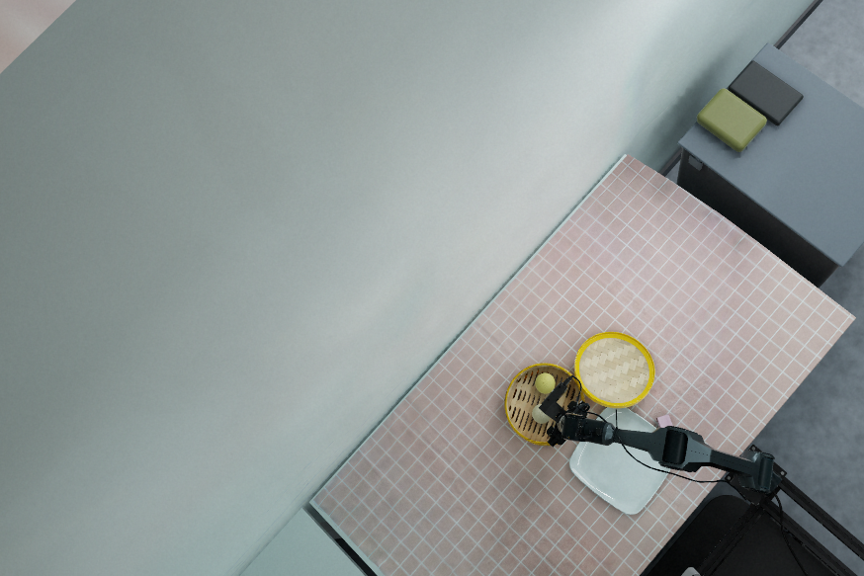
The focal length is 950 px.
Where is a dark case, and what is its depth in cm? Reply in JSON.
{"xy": [754, 85], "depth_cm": 284.0}
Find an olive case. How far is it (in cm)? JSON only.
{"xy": [719, 115], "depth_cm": 280.9}
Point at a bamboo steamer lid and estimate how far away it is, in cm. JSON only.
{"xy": [611, 374], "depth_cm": 264.1}
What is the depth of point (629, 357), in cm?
266.5
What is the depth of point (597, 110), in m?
2.38
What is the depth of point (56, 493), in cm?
149.5
